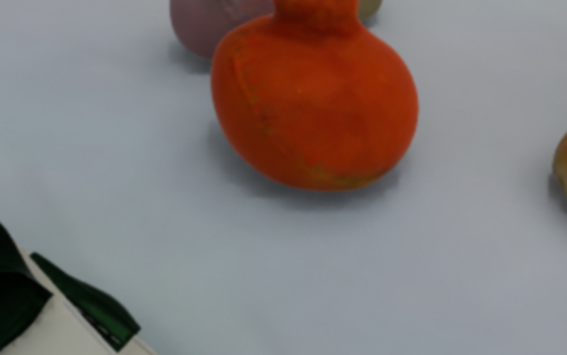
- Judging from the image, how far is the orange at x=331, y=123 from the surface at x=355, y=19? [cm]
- ~4.6 centimeters
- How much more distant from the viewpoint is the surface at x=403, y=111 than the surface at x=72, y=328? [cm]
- ~9.1 centimeters
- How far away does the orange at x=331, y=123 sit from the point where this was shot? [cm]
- ~23.0 centimeters
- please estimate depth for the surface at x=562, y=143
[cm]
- ~25.5 centimeters
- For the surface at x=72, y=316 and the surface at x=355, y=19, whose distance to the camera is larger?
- the surface at x=355, y=19
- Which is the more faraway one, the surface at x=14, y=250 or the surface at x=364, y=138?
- the surface at x=364, y=138
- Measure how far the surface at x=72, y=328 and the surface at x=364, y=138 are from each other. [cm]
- ~12.2 centimeters
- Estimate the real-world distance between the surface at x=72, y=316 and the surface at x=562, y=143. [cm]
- ~19.6 centimeters
